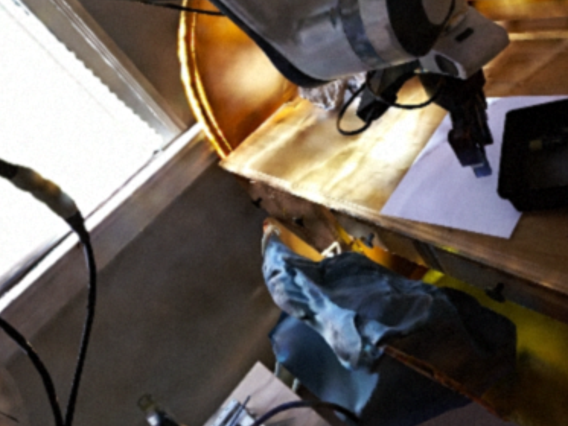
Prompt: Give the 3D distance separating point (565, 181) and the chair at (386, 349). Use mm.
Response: 314

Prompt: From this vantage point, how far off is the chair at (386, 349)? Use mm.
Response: 509

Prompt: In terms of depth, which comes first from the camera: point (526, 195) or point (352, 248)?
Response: point (526, 195)

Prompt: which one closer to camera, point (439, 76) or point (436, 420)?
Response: point (439, 76)

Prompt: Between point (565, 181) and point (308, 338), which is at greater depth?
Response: point (308, 338)

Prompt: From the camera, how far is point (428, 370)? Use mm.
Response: 487

